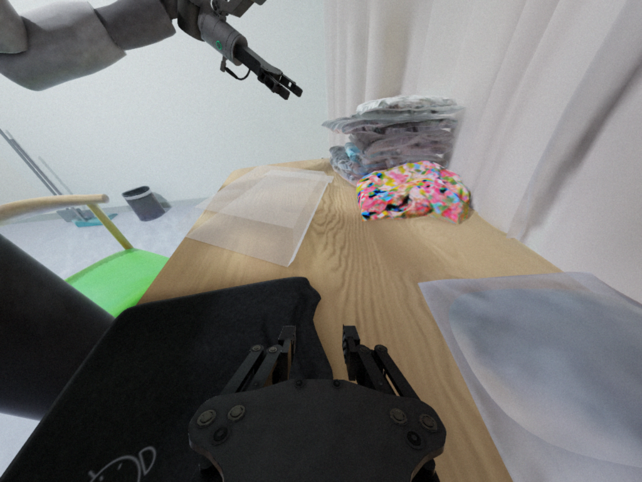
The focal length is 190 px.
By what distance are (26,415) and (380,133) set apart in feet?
2.30

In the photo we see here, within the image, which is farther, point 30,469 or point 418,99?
point 418,99

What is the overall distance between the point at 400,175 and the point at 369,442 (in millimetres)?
471

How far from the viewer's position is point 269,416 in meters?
0.07

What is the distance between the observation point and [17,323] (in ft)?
0.67

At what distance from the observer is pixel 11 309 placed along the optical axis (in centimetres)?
20.1

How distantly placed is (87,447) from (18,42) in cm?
60.5

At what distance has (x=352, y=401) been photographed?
3.04 inches

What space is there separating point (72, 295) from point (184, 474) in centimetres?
27.7

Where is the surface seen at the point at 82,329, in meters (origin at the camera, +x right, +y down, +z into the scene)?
(-0.316, 0.117, 0.257)

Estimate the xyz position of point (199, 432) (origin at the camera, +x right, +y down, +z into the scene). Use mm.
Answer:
(-41, 64, 65)

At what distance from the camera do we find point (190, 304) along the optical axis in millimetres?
257

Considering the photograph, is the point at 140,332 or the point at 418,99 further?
the point at 418,99

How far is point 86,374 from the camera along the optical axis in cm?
19.9

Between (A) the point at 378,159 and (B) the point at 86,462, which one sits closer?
(B) the point at 86,462

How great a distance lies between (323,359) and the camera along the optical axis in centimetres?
19.7

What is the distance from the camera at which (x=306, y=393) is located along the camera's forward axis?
80 mm
